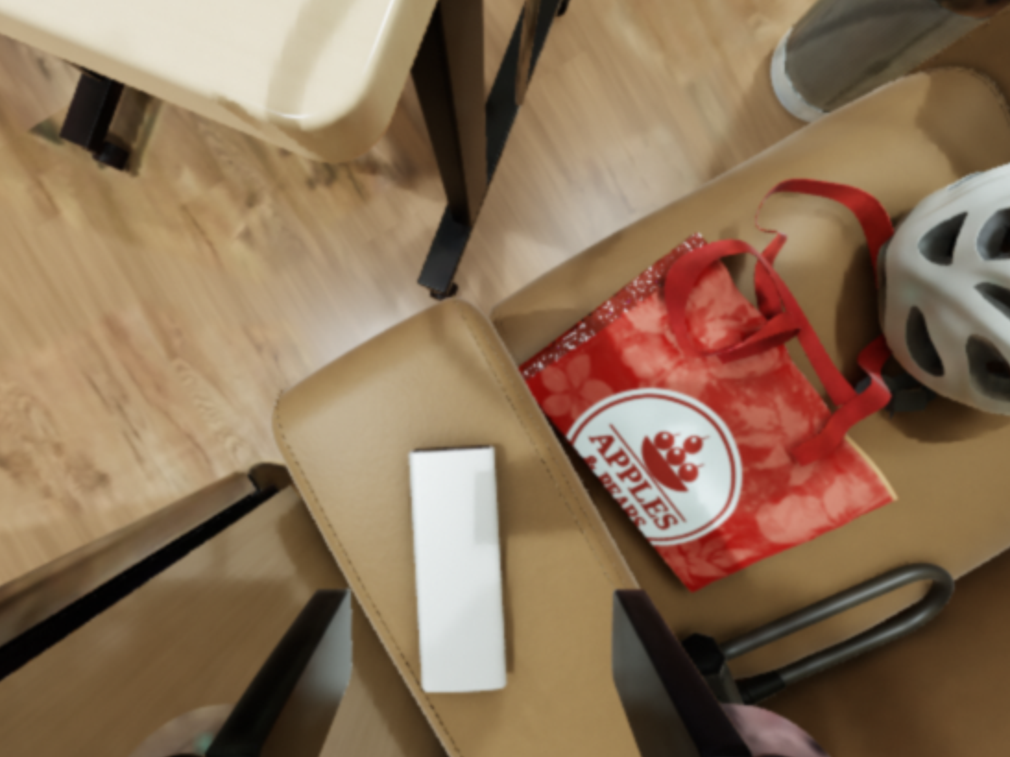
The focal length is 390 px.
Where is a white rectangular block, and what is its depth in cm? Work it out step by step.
Pixel: (449, 636)
Edges: (451, 447), (464, 692)
Size in pixels = √((464 - 451)² + (692 - 447)²) = 245 px
Physical size ≈ 9.3 cm
Distance from the camera = focal length × physical size / size in pixels = 390 × 9.3 / 245 = 14.8 cm
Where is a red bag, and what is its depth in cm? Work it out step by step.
Pixel: (709, 492)
Edges: (637, 275), (832, 529)
Size in pixels = √((832 - 637)² + (529 - 275)²) = 320 px
Physical size ≈ 28.9 cm
Distance from the camera = focal length × physical size / size in pixels = 390 × 28.9 / 320 = 35.2 cm
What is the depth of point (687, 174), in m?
0.829
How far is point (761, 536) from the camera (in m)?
0.366
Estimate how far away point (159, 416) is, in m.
0.849
